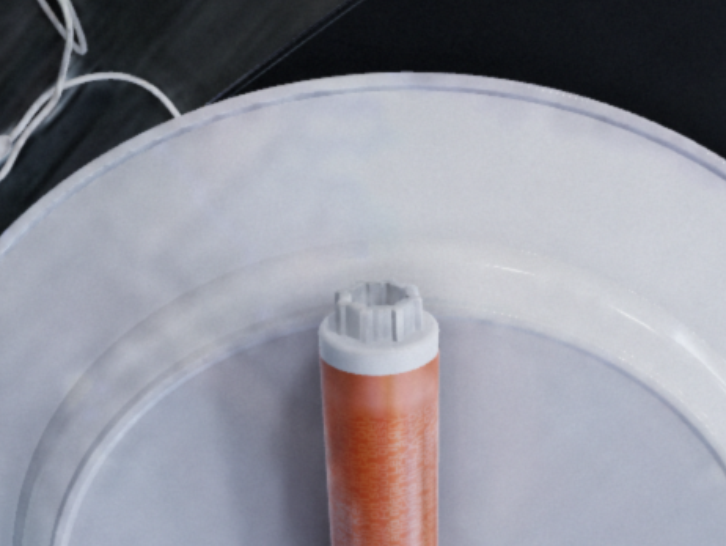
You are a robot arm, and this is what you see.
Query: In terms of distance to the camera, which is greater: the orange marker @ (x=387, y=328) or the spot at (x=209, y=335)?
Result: spot at (x=209, y=335)
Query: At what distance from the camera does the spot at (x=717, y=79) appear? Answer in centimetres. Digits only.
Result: 11.4
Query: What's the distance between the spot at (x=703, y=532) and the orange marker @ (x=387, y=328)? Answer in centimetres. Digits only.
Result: 7.0
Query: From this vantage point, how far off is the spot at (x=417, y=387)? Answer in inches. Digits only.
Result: 3.9
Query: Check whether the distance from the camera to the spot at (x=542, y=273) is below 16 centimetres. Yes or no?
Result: Yes
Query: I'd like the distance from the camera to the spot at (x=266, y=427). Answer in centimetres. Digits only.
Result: 12.4
